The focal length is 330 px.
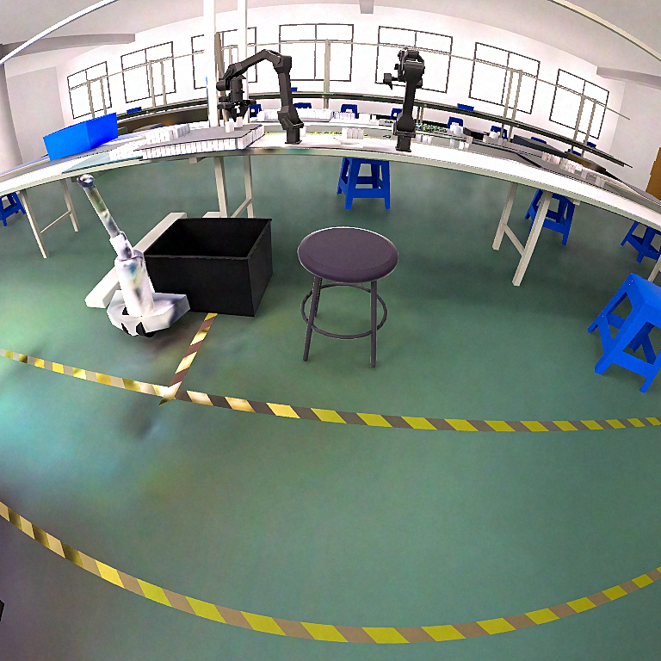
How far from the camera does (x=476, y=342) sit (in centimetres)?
149.1

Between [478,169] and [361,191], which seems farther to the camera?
[361,191]

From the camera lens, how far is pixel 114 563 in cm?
71.1

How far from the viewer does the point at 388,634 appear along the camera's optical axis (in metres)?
0.637

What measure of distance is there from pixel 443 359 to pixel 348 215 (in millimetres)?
1509

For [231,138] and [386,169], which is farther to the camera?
[386,169]

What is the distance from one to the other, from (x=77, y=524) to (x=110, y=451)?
316 mm

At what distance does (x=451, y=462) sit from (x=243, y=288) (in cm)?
111.1

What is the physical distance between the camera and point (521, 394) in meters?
1.261

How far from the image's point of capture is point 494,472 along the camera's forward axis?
1.009 meters

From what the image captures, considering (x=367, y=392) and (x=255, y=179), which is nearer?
(x=367, y=392)

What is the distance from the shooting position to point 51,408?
1.093m

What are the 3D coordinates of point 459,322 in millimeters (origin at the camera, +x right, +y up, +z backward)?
(644, 41, -1592)

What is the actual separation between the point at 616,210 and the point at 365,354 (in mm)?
1434

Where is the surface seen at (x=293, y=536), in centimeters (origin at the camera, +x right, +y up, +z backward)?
(-11.1, -61.1, -86.0)

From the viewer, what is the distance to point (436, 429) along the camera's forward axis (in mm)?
1149

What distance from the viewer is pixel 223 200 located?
170.6 centimetres
